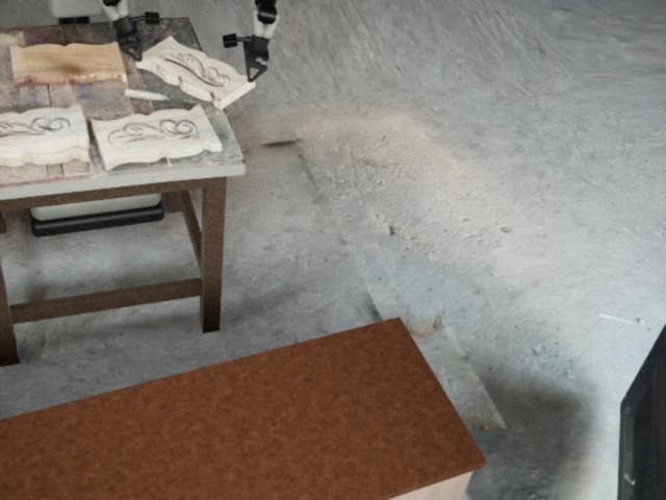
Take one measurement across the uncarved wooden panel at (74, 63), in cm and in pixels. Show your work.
Real size ≈ 32.8 cm
Edge pixels: (12, 66), (122, 61)
Size in the image = sqrt((122 - 12)^2 + (66 - 61)^2) = 110 px
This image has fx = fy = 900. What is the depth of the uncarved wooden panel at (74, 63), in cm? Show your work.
Depth = focal length * real size / size in the image = 900 * 32.8 / 110 = 268.4 cm
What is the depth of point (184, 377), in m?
2.170
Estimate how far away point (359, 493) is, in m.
2.001
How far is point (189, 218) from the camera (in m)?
3.220
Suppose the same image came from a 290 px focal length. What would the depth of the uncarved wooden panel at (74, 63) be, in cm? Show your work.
Depth = focal length * real size / size in the image = 290 * 32.8 / 110 = 86.5 cm
